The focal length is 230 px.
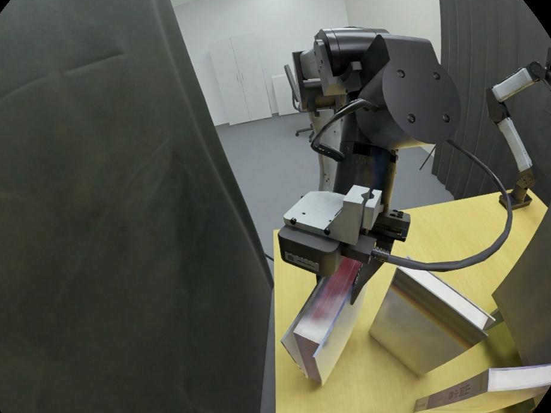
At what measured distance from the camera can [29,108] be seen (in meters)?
0.213

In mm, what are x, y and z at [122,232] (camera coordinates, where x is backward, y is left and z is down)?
(-452, 359, 60)

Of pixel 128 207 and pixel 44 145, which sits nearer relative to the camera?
pixel 44 145

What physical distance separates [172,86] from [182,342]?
0.733 metres

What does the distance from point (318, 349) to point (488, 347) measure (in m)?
0.479

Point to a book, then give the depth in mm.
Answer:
(436,314), 220 mm

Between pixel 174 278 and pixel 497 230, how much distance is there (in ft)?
3.339

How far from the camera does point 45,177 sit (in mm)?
264

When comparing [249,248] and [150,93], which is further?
[249,248]

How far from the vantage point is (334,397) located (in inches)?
12.17

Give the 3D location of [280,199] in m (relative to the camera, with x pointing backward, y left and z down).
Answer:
(-2.149, -0.051, -0.067)

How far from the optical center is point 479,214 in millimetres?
569

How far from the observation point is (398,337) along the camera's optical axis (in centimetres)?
31.3

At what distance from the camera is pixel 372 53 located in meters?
0.118

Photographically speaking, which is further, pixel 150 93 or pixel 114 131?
pixel 150 93

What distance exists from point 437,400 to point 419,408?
0.071m

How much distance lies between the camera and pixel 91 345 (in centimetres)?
28.3

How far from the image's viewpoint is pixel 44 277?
237 millimetres
